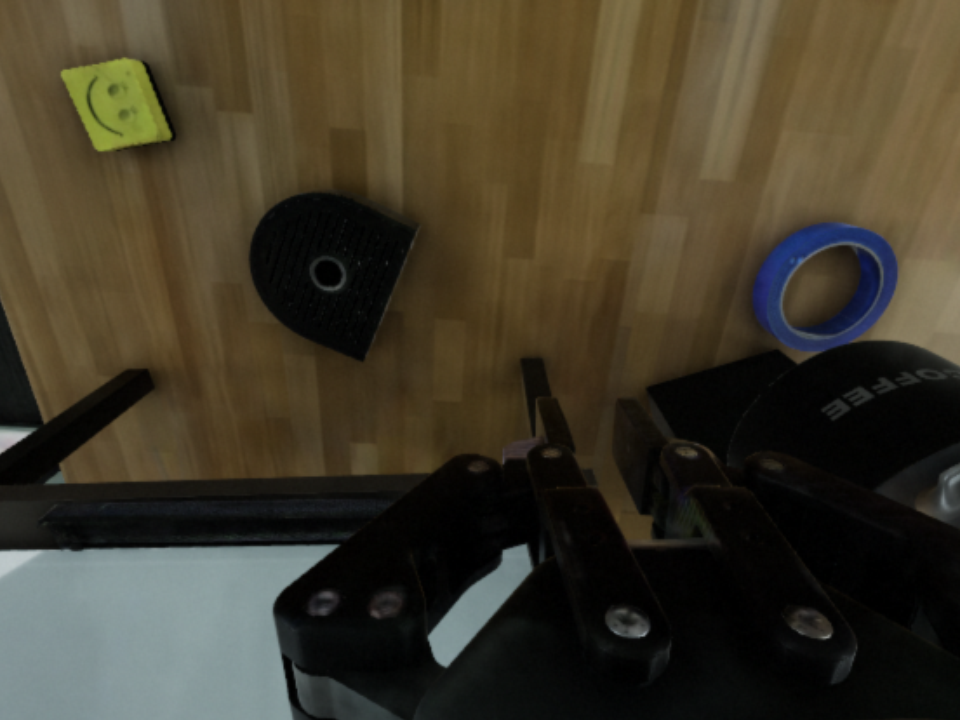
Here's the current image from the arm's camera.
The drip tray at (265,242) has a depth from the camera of 377 millimetres.
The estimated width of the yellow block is 55 millimetres.
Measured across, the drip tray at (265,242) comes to 101 millimetres.
